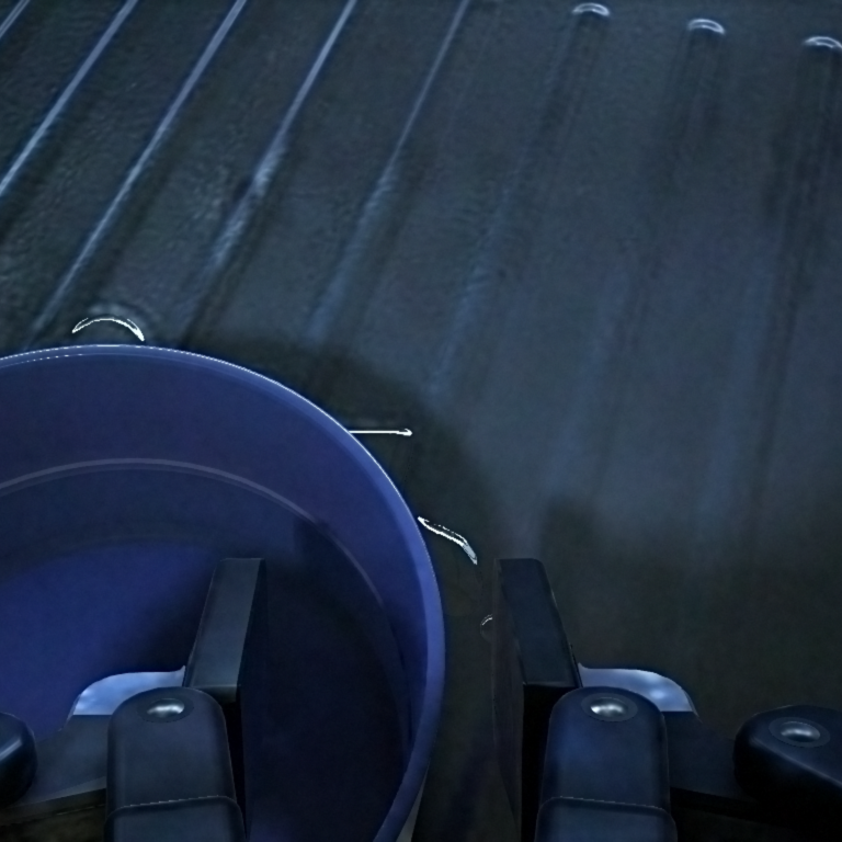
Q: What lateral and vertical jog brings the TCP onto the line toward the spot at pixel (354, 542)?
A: Left 0.4 centimetres and up 0.2 centimetres
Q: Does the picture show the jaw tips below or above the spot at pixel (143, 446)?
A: Below
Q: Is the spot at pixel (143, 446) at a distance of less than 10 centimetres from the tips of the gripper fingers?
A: Yep
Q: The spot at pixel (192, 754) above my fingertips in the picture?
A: Nope
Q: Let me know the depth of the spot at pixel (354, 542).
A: ~20.4 centimetres
